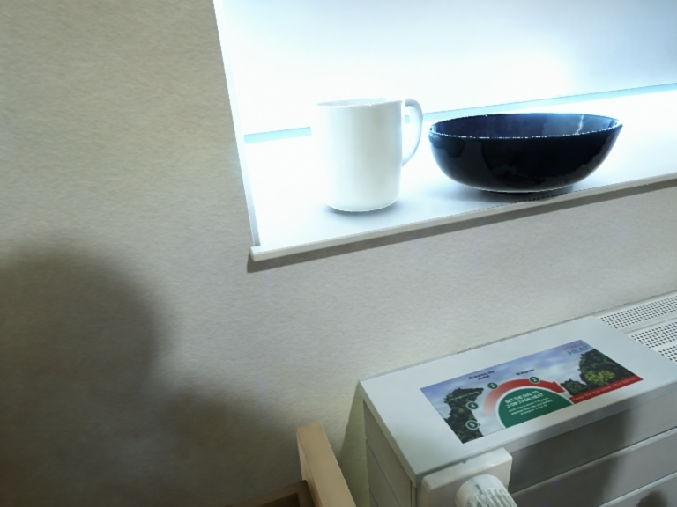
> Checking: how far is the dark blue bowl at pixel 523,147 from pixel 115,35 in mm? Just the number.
322
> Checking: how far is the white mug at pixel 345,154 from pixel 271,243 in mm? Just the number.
107
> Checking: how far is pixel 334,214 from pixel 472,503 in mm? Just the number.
272
